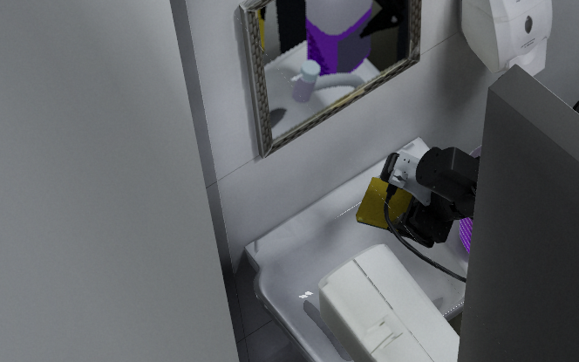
- direct distance the framed mirror seen at (x=331, y=64)–the spot at (x=486, y=161): 3.0 feet
- deeper object, the spot at (x=486, y=161) vs the framed mirror seen at (x=331, y=64): the framed mirror seen at (x=331, y=64)
- nearer to lens (the spot at (x=367, y=27) / the spot at (x=479, y=261)): the spot at (x=479, y=261)
- depth of the spot at (x=280, y=108): 8.0 feet
- the spot at (x=272, y=251) distance from lens: 9.0 feet
- the spot at (x=326, y=79) distance from the spot at (x=479, y=261): 2.6 feet
